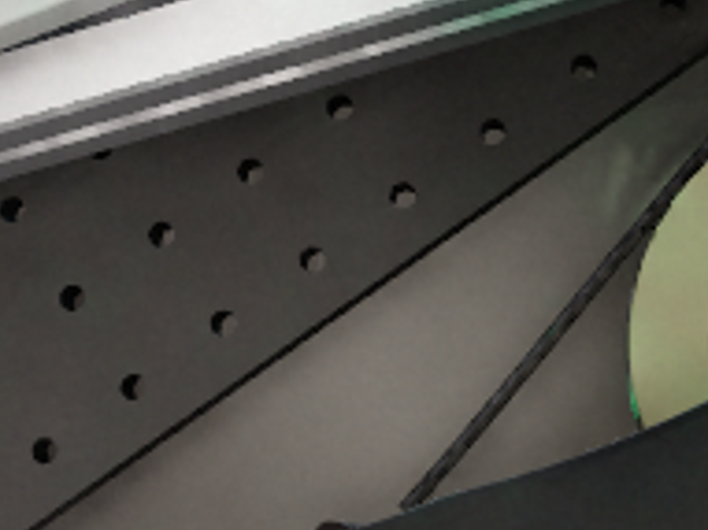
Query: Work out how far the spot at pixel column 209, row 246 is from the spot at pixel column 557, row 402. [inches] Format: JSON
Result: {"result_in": 3.5}
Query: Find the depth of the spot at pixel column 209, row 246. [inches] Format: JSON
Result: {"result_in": 14.9}
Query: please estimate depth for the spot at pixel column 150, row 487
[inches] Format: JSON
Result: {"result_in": 15.2}
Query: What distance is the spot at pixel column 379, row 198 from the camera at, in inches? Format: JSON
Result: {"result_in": 14.8}
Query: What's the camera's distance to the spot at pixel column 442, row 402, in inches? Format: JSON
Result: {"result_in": 15.0}
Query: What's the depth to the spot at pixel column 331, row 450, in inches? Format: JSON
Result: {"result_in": 15.0}
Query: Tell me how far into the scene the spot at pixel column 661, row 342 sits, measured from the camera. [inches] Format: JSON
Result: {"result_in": 13.8}
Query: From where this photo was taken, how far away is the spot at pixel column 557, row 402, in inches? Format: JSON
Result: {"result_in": 14.8}
